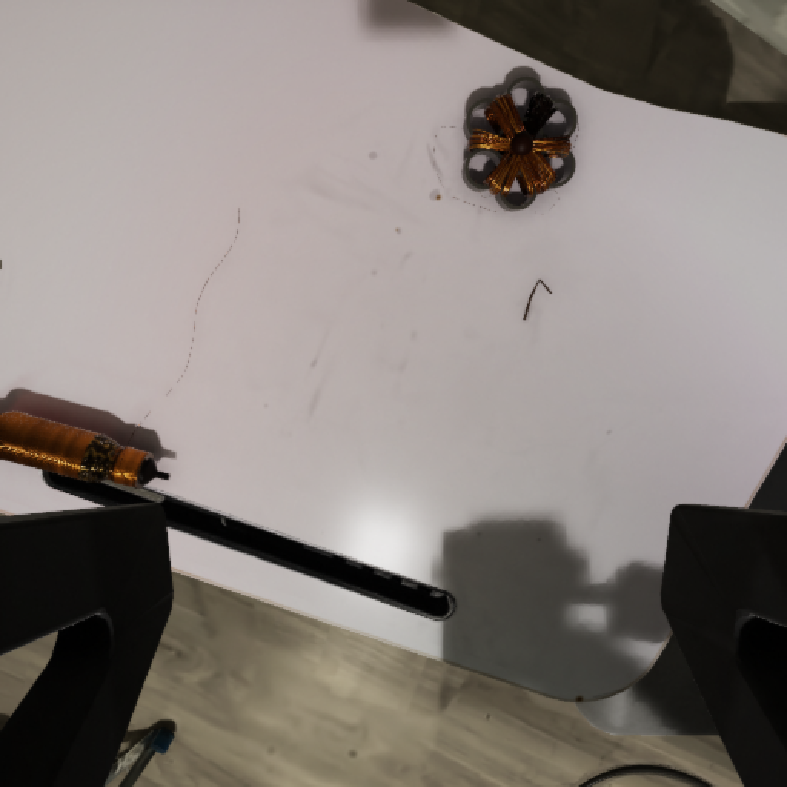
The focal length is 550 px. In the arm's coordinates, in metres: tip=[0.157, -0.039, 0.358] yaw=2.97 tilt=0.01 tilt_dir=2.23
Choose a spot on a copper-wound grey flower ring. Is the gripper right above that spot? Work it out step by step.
Copper-wound grey flower ring: at (511, 143)
Where the gripper would land: (393, 320)
Offset right in the picture: about 0.062 m
Offset up in the picture: about 0.095 m
Picture right, in the arm's axes = (cos(yaw), sin(yaw)) = (cos(2.97), sin(2.97)) = (-0.985, 0.171)
Picture up, in the arm's axes = (-sin(yaw), cos(yaw)) = (-0.171, -0.985)
Move = offset right * picture right + offset up * picture up = 0.062 * (-0.985, 0.171) + 0.095 * (-0.171, -0.985) = (-0.077, -0.083) m
Target = tip + move = (0.157, -0.039) + (-0.077, -0.083) = (0.080, -0.122) m
Length of the move = sqrt((-0.077)^2 + (-0.083)^2) = 0.113 m
Lined up (within 0.02 m)? 0.113 >= 0.02, so no
